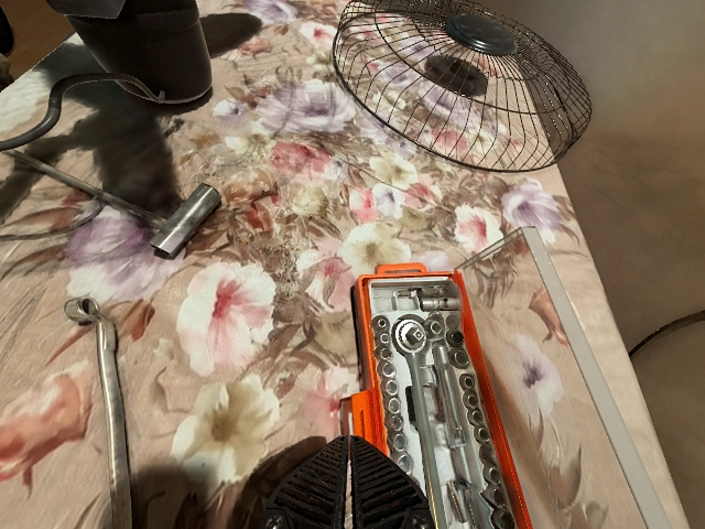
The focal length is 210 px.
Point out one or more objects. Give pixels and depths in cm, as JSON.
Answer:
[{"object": "offset ring spanner", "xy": [123, 509], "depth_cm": 13.5}, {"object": "dark grey power cord", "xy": [55, 107], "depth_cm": 15.0}, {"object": "silver ratchet wrench", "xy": [404, 335], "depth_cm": 18.8}]

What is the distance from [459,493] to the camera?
0.166 meters

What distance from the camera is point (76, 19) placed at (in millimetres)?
196

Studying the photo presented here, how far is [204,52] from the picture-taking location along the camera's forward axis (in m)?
0.259

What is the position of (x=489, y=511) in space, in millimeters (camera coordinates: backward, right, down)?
(-153, 100, 180)

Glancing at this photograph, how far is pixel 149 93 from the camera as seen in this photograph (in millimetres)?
218

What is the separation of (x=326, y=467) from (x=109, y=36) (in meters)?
0.400

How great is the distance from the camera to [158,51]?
22.2cm

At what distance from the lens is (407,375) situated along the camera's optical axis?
177mm

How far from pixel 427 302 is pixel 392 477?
0.473 feet

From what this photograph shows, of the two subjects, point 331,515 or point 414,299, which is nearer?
point 331,515

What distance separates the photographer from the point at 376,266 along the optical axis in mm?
234

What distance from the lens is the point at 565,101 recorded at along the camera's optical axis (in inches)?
13.63

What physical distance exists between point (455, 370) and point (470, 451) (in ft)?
0.191

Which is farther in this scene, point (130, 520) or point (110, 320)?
point (110, 320)

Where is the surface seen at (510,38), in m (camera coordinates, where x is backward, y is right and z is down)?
(-0.361, 0.271, -0.388)

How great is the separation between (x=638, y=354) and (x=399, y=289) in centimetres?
33.1
